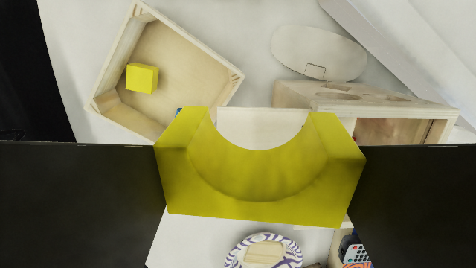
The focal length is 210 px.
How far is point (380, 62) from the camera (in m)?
0.316
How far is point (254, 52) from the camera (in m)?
0.292
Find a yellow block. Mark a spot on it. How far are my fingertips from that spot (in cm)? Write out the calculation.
Where the fingertips would meet: at (250, 156), depth: about 8.4 cm
Yellow block: at (291, 179), depth: about 7.2 cm
Forward = object depth - fingertip depth = 7.2 - 8.4 = -1.2 cm
Right of the fingertips: about 1.3 cm
Down from the fingertips: about 0.7 cm
Total distance = sqrt(forward^2 + right^2 + down^2) = sqrt((-1.2)^2 + 1.3^2 + 0.7^2) = 1.9 cm
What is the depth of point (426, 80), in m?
0.210
